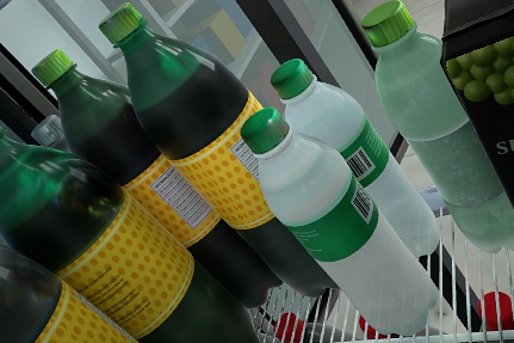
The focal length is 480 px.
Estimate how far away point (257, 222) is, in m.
0.403
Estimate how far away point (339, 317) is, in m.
1.391
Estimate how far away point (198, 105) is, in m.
0.355
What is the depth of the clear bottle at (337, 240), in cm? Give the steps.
Actual size ≈ 6.0 cm
Edges: (314, 259), (379, 208)
Apparent size = √((379 - 314)² + (259 - 208)²) = 83 px
Depth = focal length × actual size / apparent size = 480 × 6.0 / 83 = 34.7 cm
